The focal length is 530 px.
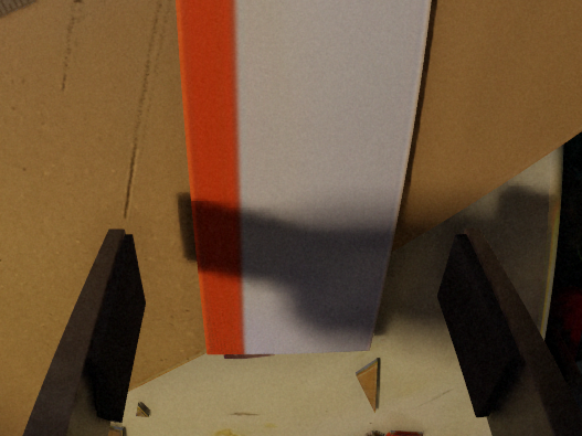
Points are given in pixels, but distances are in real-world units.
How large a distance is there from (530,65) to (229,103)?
3.17 inches

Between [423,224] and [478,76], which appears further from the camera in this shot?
[423,224]

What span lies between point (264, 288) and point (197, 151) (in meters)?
0.052

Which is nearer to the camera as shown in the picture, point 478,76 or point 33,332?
point 478,76

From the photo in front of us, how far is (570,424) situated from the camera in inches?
3.28

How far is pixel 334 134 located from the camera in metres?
0.133

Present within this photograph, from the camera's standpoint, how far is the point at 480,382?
0.110 meters

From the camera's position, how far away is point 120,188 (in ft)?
0.465

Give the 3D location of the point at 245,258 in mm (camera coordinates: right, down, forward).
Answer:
(-13, 12, 156)

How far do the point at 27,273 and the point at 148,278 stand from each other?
0.042 metres

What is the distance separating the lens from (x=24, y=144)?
0.131m

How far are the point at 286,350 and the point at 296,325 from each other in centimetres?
1.4

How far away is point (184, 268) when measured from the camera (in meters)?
0.161

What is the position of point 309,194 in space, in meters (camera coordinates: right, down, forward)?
(0.005, -0.006, 0.143)

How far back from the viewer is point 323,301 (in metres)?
0.169

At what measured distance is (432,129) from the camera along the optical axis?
0.137 metres

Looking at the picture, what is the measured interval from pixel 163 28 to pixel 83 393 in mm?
82

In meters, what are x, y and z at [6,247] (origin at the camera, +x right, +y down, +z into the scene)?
(-0.091, 0.010, 0.152)

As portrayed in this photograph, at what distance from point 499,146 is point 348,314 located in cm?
7.3

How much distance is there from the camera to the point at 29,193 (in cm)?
14.1
